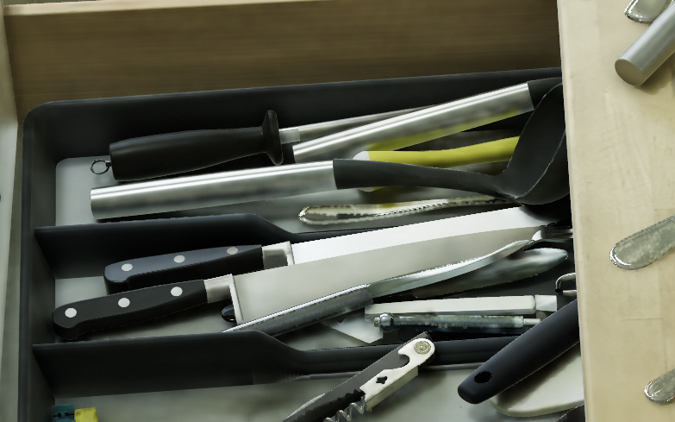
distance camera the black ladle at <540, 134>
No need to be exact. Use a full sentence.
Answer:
Relative to the camera, the black ladle at <540, 134> sits at a depth of 2.8 m.
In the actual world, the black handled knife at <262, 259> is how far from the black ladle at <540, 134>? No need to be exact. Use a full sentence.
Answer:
The black handled knife at <262, 259> and the black ladle at <540, 134> are 0.2 m apart.
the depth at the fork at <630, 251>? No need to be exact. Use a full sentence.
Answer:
Seen from the camera, the fork at <630, 251> lies at a depth of 2.4 m.
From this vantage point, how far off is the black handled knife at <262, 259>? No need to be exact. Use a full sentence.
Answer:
The estimated depth of the black handled knife at <262, 259> from the camera is 2.7 m.
